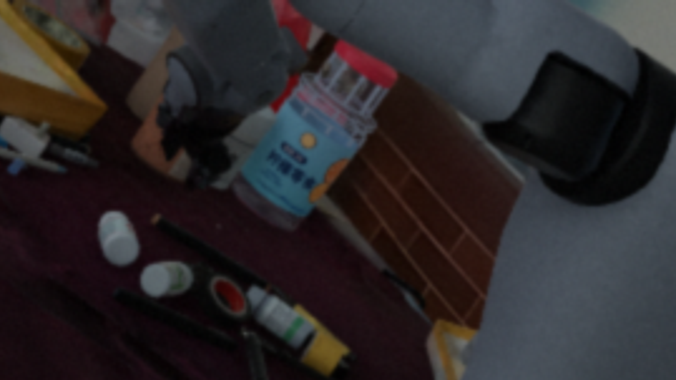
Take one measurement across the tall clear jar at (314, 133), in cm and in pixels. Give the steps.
True size ≈ 10.3 cm
Edge pixels: (279, 110), (350, 158)
Size in the image = √((350 - 279)² + (158 - 110)²) = 86 px
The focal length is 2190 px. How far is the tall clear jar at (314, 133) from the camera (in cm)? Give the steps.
Distance from the camera = focal length × true size / size in the image = 2190 × 10.3 / 86 = 262.3 cm
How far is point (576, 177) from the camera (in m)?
1.757
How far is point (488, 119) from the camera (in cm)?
172.4
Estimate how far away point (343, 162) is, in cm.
268.7
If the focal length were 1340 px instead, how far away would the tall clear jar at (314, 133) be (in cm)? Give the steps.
Distance from the camera = focal length × true size / size in the image = 1340 × 10.3 / 86 = 160.5 cm
